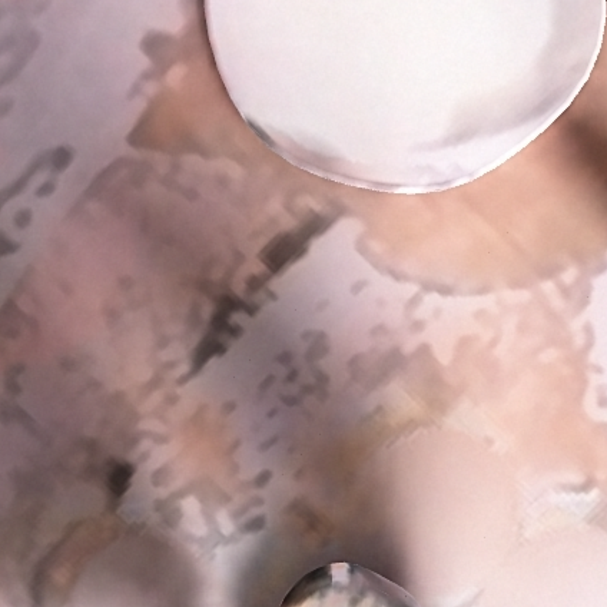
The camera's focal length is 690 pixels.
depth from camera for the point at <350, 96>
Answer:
Around 11.9 centimeters.
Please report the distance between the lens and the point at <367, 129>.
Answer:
Approximately 12.0 centimeters.
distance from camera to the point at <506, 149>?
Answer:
It's 12.2 centimeters away.
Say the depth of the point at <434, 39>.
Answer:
Roughly 11.7 centimeters.
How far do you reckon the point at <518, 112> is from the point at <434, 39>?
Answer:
About 2.0 centimeters, straight-line.
